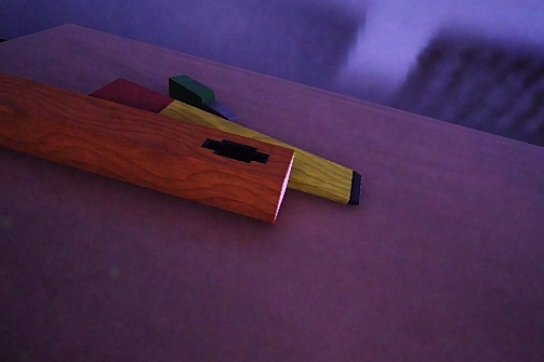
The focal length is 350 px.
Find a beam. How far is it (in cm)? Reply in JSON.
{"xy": [185, 147], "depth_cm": 13.2}
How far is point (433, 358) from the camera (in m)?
0.10
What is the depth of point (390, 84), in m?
1.49
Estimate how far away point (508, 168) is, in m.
0.21
